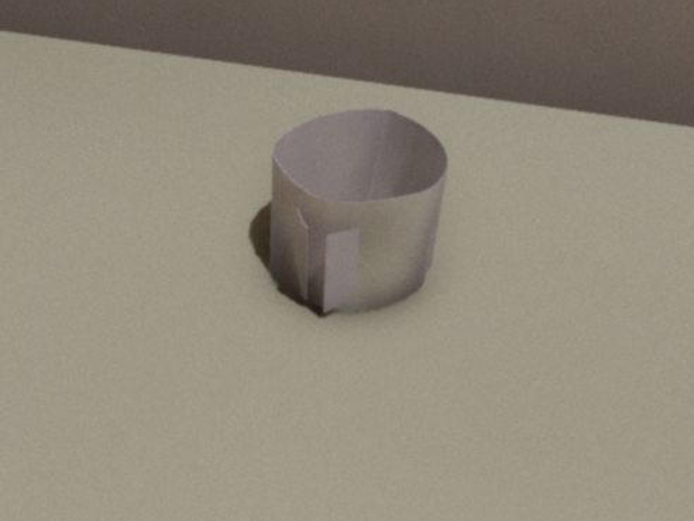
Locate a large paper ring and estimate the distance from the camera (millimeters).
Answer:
(322,211), 132 millimeters

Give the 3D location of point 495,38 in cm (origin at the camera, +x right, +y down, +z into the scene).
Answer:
(9.1, -13.6, 32.2)

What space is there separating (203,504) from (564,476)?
0.278 feet

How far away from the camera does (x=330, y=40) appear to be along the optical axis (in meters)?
0.324

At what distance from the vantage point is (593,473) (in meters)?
0.129

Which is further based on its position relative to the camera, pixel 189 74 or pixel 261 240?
pixel 189 74

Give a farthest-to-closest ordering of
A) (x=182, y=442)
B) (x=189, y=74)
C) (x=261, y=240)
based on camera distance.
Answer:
(x=189, y=74) > (x=261, y=240) > (x=182, y=442)

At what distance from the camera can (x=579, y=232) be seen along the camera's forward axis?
20.5 cm

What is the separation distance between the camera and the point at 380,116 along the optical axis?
0.174 metres

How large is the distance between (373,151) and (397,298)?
5.5 centimetres

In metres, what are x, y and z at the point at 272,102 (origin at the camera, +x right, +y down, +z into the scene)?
(-0.037, -0.078, 0.253)

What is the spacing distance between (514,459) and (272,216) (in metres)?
0.091

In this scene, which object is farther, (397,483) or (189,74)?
(189,74)

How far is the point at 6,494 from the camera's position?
0.104 metres

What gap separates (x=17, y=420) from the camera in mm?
116

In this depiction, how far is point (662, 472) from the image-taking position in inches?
5.21

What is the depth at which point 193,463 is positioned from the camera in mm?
116

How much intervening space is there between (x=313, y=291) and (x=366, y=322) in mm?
18
